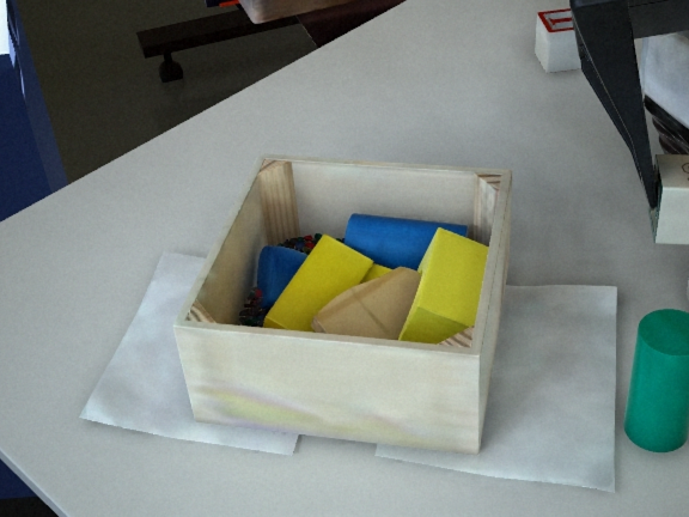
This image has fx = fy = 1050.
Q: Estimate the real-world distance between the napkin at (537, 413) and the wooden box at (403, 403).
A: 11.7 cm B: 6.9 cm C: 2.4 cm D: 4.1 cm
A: B
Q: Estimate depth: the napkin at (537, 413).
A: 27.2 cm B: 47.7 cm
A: B
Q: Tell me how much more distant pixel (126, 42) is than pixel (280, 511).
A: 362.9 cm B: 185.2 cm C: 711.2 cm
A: B
